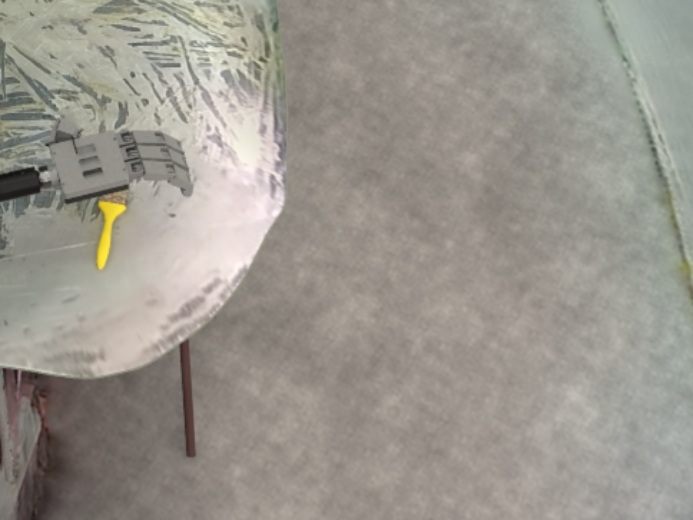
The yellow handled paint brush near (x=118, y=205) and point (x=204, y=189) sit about 0.17 m from each other.
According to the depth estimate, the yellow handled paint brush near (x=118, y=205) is 2.41 m from the camera.
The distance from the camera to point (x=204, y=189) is 2.48 m.
